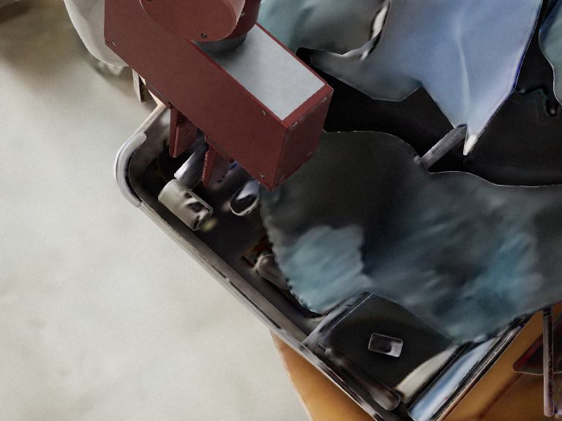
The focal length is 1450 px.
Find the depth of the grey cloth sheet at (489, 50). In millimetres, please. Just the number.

1021

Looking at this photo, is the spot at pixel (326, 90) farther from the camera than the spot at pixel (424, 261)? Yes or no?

no

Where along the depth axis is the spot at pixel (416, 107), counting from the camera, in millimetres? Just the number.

1113

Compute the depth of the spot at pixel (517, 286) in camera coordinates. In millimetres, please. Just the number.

1024

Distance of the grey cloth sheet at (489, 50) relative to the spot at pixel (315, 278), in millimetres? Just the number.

202

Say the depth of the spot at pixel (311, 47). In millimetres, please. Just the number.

1065

